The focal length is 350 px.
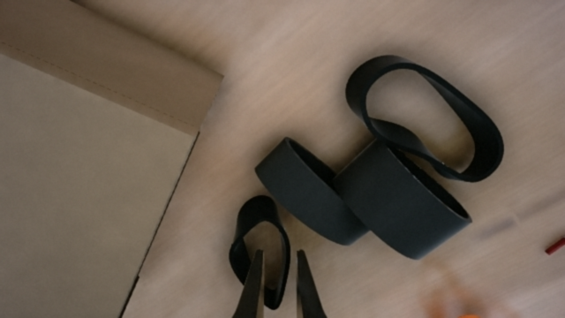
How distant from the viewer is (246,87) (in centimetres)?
11.6

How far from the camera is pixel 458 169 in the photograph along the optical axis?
132 millimetres

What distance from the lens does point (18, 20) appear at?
77 mm

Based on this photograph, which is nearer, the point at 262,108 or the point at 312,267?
the point at 262,108

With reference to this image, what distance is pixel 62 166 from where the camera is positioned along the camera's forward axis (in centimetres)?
7.6

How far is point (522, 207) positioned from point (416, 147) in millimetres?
64

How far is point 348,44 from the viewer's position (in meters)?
0.109

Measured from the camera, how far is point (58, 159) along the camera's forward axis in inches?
2.95

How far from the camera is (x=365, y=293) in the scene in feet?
0.545

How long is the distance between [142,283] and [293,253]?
7.2 centimetres

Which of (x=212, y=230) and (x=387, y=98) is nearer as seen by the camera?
(x=387, y=98)

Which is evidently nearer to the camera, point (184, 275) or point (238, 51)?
point (238, 51)

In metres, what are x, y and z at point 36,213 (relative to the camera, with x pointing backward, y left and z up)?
(-0.082, 0.058, -0.013)

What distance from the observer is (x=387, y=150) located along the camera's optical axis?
11.0 centimetres

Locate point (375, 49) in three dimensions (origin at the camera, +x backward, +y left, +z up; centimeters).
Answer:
(-11.0, -2.9, 3.4)

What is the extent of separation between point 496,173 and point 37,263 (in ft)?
0.502

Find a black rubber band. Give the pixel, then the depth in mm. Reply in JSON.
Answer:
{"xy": [264, 204], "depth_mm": 133}

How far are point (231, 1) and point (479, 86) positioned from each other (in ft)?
0.278
